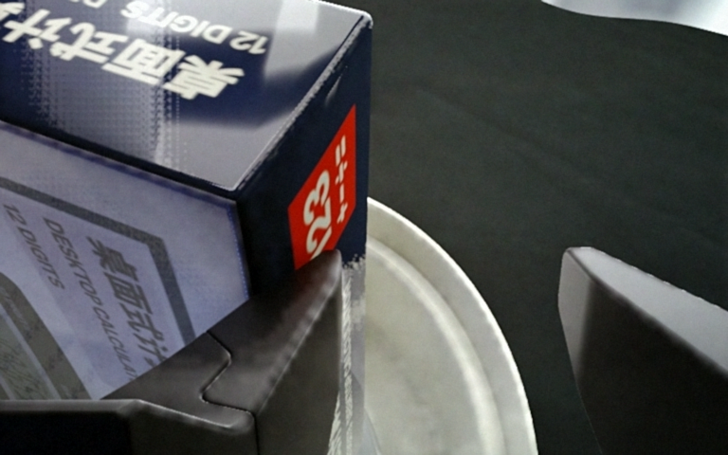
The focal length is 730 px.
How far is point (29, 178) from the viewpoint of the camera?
0.091 m

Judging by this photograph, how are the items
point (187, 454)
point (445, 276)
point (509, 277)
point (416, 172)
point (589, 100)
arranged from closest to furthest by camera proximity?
point (187, 454), point (445, 276), point (509, 277), point (416, 172), point (589, 100)

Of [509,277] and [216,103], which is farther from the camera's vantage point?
[509,277]

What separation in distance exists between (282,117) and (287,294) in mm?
22

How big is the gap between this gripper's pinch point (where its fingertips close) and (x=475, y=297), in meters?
0.109

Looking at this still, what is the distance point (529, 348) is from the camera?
269 millimetres

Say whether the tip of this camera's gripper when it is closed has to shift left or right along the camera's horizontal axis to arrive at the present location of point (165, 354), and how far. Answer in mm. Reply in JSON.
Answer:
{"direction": "left", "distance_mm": 45}

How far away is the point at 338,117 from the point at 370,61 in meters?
0.012

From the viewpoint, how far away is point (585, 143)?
13.29 inches

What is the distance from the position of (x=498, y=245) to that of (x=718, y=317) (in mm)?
220

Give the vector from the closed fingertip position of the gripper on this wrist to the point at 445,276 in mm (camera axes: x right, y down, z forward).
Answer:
(12, 7, 117)

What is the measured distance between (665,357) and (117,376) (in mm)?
99

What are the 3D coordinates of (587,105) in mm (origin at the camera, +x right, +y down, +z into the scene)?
(108, -59, 355)

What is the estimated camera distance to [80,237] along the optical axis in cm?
9.8

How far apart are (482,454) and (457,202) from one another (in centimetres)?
13.5

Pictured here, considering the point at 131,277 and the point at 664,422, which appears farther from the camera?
the point at 131,277

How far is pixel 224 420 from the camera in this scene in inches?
2.35

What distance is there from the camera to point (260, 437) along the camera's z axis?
2.51 inches

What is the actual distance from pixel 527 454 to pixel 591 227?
0.140 metres

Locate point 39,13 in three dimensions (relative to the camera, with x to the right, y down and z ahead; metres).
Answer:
(-0.043, -0.028, 0.097)

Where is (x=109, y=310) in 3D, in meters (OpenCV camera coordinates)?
(-0.040, 0.013, 0.114)

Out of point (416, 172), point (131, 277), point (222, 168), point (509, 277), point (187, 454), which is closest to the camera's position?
point (187, 454)

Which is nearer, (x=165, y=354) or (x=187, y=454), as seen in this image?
(x=187, y=454)

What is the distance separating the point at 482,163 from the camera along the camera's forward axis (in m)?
0.330

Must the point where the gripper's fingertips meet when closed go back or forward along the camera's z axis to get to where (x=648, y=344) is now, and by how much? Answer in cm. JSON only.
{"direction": "back", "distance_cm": 3.2}

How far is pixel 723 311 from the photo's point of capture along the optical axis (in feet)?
0.271

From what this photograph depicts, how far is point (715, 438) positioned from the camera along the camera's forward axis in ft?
0.228
